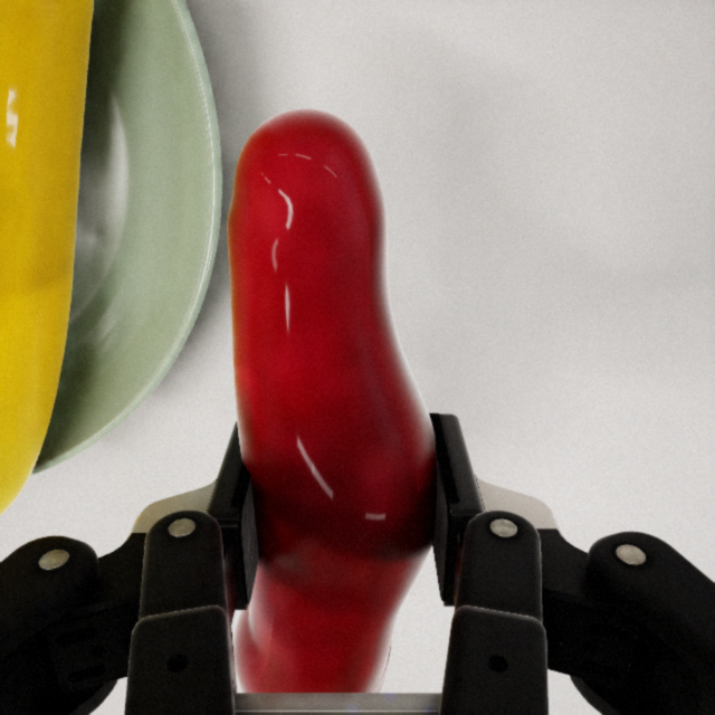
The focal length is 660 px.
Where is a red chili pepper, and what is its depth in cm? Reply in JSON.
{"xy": [373, 451], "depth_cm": 11.7}
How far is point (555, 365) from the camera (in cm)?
21.6
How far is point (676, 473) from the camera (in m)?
0.232
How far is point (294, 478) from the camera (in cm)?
11.8
